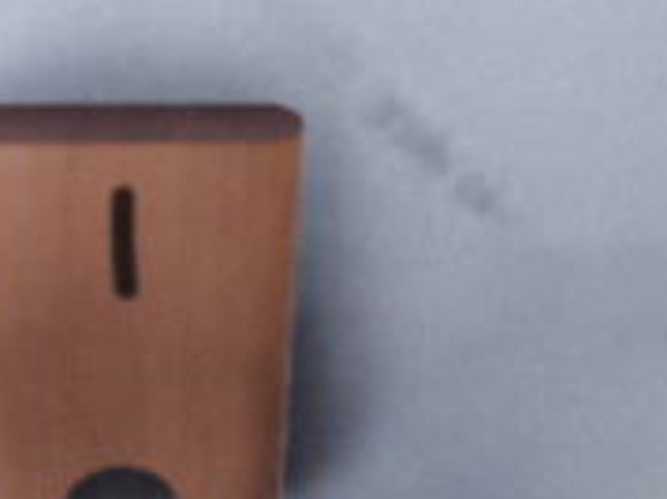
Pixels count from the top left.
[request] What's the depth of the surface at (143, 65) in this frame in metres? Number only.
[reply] 0.135
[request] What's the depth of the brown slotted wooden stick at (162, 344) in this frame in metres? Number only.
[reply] 0.135
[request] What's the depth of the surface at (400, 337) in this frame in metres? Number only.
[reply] 0.148
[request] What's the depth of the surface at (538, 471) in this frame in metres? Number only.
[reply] 0.156
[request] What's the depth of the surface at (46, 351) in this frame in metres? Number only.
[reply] 0.134
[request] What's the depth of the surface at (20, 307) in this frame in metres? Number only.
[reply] 0.132
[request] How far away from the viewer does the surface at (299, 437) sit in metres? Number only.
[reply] 0.151
